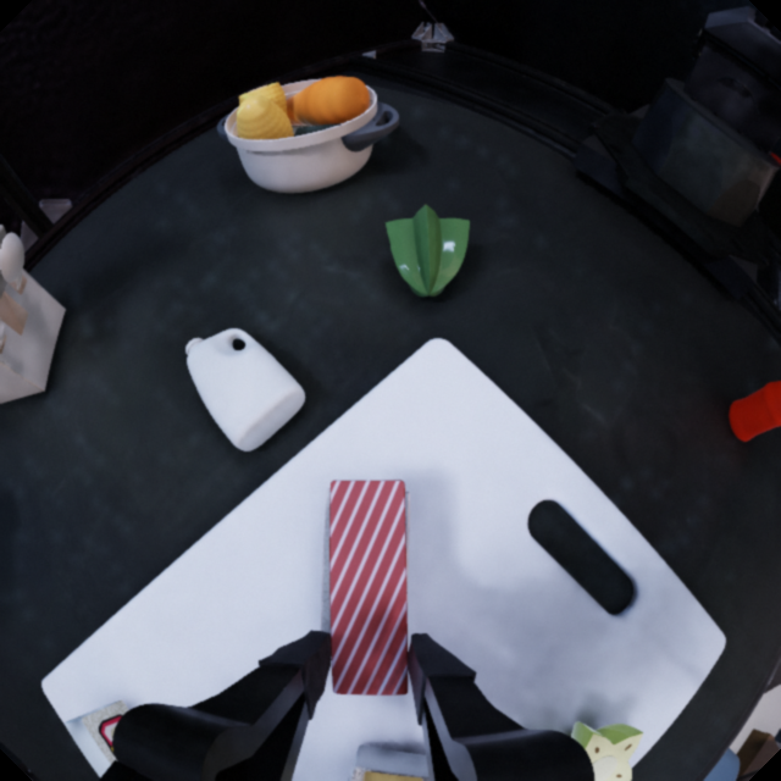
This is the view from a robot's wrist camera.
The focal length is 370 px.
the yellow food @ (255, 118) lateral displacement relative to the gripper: 7.9cm to the left
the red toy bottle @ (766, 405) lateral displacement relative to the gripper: 23.9cm to the right
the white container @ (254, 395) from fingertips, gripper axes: 5.3cm to the left; 8.6cm up; 4.9cm forward
